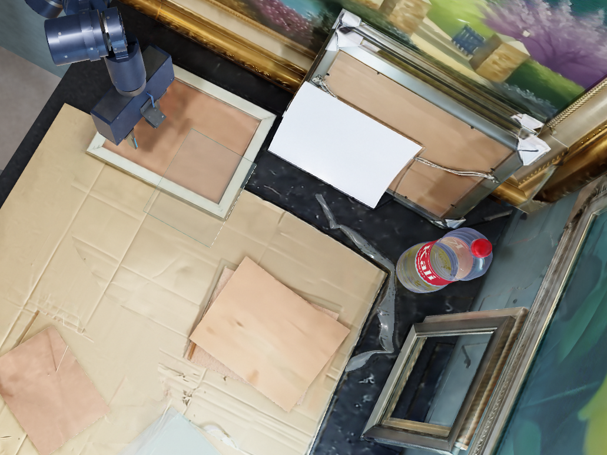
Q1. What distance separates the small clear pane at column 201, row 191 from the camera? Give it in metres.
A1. Roughly 1.57 meters

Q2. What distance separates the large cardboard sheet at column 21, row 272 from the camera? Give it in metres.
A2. Roughly 1.51 meters

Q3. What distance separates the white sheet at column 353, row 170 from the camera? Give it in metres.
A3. Roughly 1.58 meters

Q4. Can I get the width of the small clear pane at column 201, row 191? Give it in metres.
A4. Roughly 0.15 meters

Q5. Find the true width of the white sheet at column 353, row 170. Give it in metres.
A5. Roughly 0.25 meters

